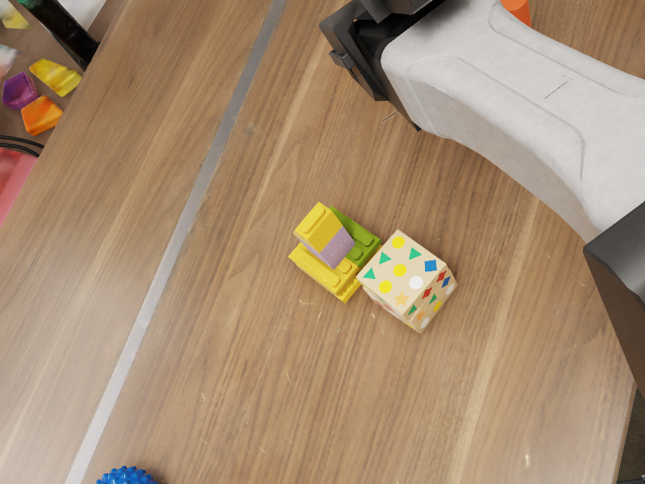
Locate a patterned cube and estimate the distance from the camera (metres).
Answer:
[386, 281], 0.578 metres

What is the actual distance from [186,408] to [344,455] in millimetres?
169

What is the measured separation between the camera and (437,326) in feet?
1.988

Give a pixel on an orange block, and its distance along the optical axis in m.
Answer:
(39,113), 1.081 m

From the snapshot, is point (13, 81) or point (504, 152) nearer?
point (504, 152)

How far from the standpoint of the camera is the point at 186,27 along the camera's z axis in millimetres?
894

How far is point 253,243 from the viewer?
2.339ft

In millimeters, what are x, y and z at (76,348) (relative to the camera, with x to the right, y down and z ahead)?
(-264, 114, 736)

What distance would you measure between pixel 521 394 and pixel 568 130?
0.353 meters

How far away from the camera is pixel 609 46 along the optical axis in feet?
2.175

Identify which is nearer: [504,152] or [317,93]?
[504,152]

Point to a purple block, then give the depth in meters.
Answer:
[24, 86], 1.115 meters

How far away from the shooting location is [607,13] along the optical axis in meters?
0.679

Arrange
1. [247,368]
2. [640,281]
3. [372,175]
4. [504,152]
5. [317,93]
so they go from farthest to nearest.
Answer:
[317,93] > [372,175] > [247,368] > [504,152] > [640,281]

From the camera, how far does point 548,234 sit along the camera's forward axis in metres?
0.606

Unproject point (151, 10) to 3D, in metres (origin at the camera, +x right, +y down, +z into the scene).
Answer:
(-0.233, -0.315, 0.934)

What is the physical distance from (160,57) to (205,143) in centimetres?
17.0

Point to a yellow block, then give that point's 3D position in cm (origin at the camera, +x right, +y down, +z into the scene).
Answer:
(62, 75), at (-41.5, -26.6, 109.3)

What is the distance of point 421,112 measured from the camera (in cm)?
35.8

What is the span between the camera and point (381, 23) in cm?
37.4

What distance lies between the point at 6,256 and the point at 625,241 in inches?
30.98
